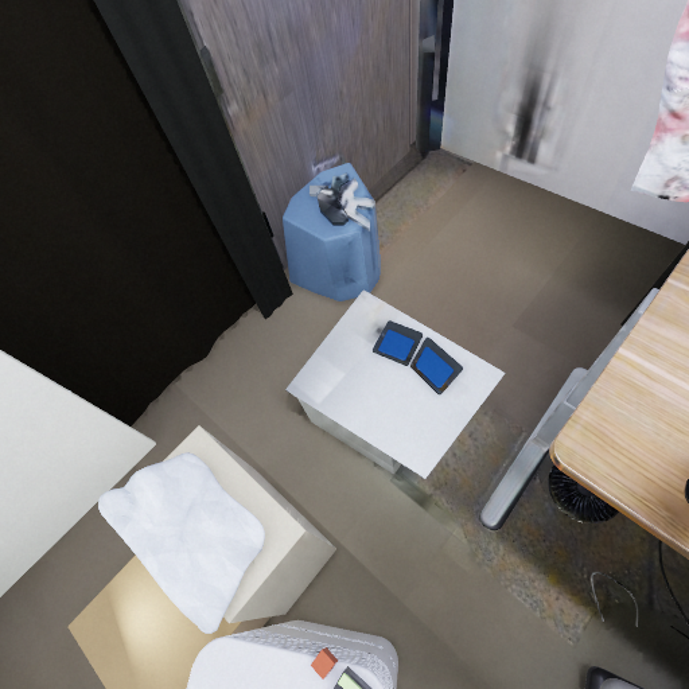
nearest pick (the blue bin at 324,272, the pale box at 267,547) ... pale box
depth to the spot at pixel 463,638 (cm) ... 126
depth to the spot at pixel 187,347 (cm) ... 170
